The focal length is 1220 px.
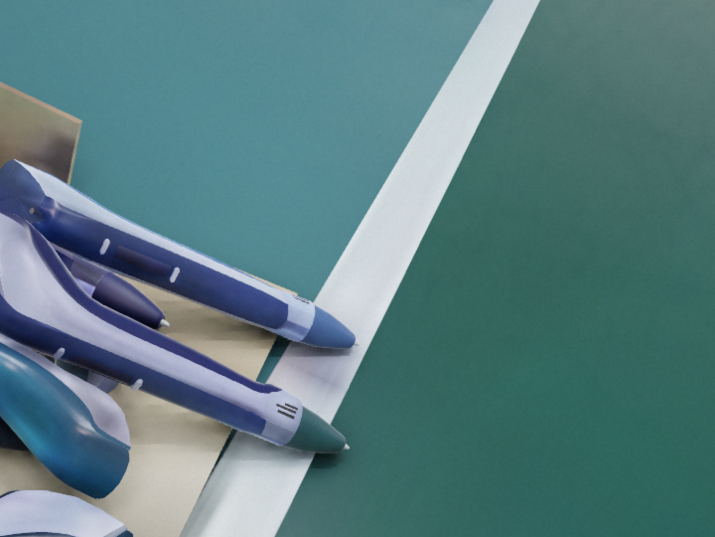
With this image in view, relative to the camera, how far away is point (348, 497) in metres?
0.530

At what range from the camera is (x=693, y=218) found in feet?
2.768

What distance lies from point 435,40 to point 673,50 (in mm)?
268

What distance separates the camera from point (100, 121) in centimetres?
69.9

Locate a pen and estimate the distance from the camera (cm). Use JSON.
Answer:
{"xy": [305, 324], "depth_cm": 58.1}

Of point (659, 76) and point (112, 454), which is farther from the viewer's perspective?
point (659, 76)

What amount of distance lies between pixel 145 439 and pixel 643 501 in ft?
0.800

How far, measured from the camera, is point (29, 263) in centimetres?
47.3

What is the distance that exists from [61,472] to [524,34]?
668mm

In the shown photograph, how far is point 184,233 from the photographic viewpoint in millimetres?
641

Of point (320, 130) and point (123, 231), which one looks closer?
point (123, 231)

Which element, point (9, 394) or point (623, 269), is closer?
point (9, 394)

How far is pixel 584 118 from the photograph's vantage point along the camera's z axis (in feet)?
3.001

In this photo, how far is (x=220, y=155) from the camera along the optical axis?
2.335ft

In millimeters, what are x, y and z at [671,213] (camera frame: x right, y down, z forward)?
(215, -38, 839)

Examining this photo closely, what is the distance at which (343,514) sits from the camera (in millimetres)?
521

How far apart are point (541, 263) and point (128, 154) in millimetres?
251

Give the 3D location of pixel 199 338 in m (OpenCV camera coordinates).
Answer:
(-0.074, 0.033, 0.572)
